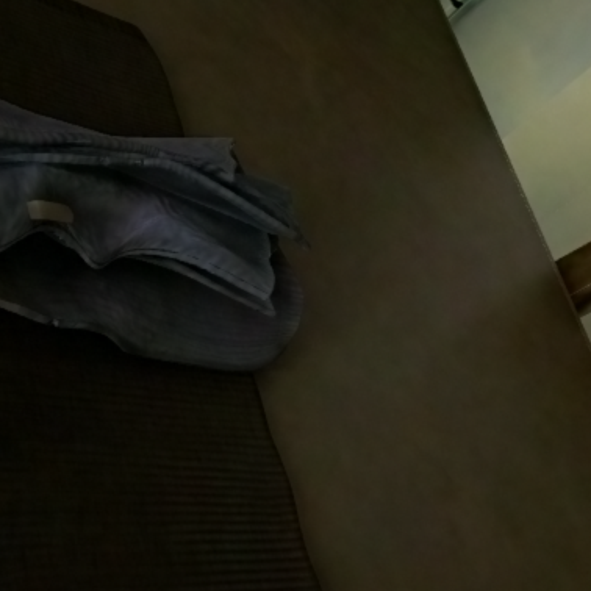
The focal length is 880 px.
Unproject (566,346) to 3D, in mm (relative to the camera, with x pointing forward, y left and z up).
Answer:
(524, -156, -29)

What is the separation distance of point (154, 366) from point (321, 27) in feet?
1.112

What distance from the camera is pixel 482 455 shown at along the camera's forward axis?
1.293 feet

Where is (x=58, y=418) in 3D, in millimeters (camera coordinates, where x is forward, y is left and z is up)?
(246, 68, -35)

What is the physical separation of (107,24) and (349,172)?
150 mm

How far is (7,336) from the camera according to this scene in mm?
249

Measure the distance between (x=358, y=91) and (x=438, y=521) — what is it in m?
0.285

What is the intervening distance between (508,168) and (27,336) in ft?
1.500

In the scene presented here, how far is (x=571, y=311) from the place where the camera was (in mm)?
559

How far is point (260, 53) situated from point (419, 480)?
248 millimetres

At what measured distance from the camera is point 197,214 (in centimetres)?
26.5

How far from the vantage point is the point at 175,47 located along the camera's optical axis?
0.418 metres

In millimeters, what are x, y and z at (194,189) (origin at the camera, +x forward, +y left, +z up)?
(254, 29, 31)

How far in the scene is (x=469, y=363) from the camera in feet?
1.425

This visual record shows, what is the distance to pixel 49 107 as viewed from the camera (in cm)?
32.2

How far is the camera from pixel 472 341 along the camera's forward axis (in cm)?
45.0

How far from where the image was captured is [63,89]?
33.4cm
